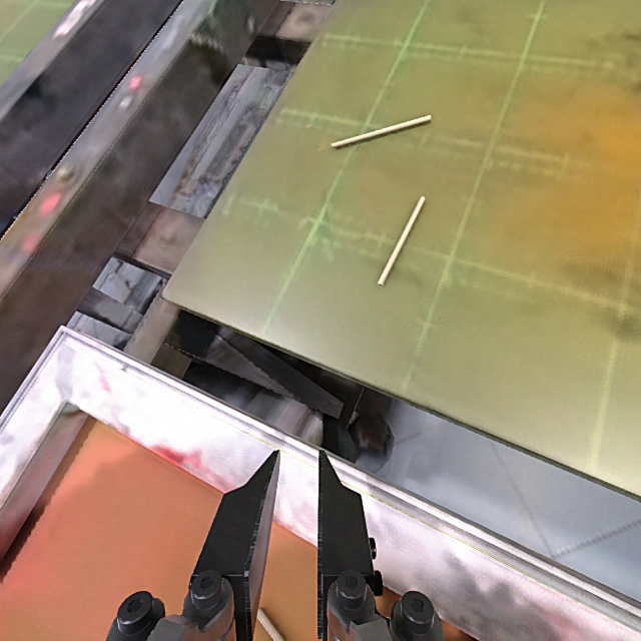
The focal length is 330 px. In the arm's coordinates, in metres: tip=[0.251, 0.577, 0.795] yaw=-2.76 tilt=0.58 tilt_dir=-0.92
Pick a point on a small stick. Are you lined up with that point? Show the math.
Small stick: pixel (392, 258)
Going straight down, the gripper lands at: (368, 439)
Error right in the picture ≈ 0.048 m
Error up in the picture ≈ 0.124 m
Picture right, in the arm's axes = (cos(yaw), sin(yaw)) = (cos(-2.76), sin(-2.76)) = (-0.928, -0.372)
Picture up, in the arm's axes = (-sin(yaw), cos(yaw)) = (0.372, -0.928)
Move = error right · picture right + error up · picture up = 0.048 · (-0.928, -0.372) + 0.124 · (0.372, -0.928) = (0.002, -0.133) m
Target = tip + move = (0.251, 0.577) + (0.002, -0.133) = (0.253, 0.444) m
Distance to move = √(0.002² + (-0.133)²) = 0.133 m
Lined up (within 0.02 m)? 0.133 ≥ 0.02, so no
